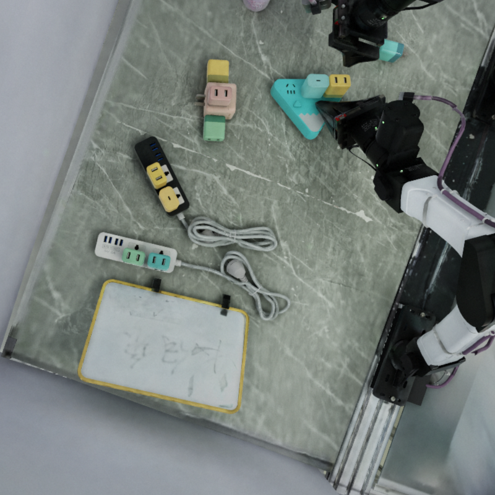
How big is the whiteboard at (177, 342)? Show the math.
Physical span: about 29.7 cm
Opposite edges: (91, 323), (245, 357)
Span in pixels = sqrt((245 - 91)^2 + (357 - 323)^2) = 158 px
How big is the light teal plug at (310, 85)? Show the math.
Physical span: about 5.2 cm
Opposite edges: (301, 85), (327, 86)
Span in pixels = sqrt((327 - 301)^2 + (86 - 85)^2) = 26 px
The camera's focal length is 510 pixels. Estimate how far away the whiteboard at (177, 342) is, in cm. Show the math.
Distance from the camera = focal length * physical span / span in pixels = 510 * 29.7 / 158 = 95.9 cm
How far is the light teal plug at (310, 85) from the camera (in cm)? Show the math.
Distance from the camera = focal length * physical span / span in pixels = 510 * 5.2 / 26 = 102.0 cm
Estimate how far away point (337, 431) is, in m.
1.06
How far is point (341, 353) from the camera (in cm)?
106.1
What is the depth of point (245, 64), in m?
1.04
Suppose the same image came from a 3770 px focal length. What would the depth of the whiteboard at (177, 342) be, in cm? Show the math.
Distance from the camera = focal length * physical span / span in pixels = 3770 * 29.7 / 158 = 708.7 cm
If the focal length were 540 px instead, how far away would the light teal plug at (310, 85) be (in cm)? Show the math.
Distance from the camera = focal length * physical span / span in pixels = 540 * 5.2 / 26 = 108.0 cm
